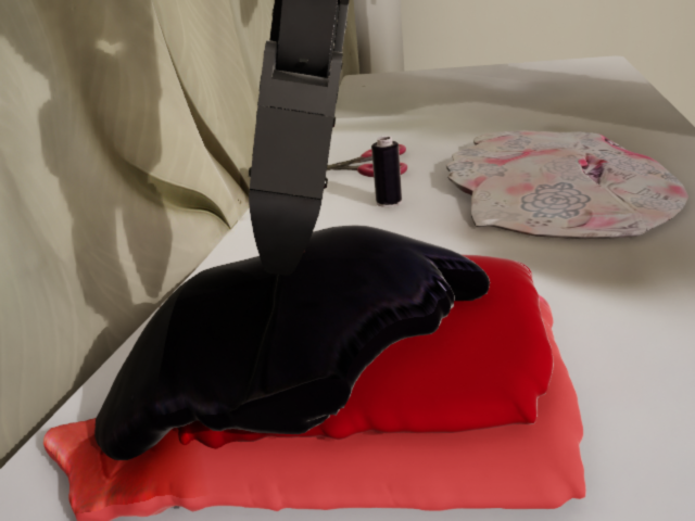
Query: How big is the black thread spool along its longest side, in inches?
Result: approx. 2.4 inches
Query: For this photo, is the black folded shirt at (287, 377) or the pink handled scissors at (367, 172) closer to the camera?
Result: the black folded shirt
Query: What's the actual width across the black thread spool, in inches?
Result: approx. 0.9 inches
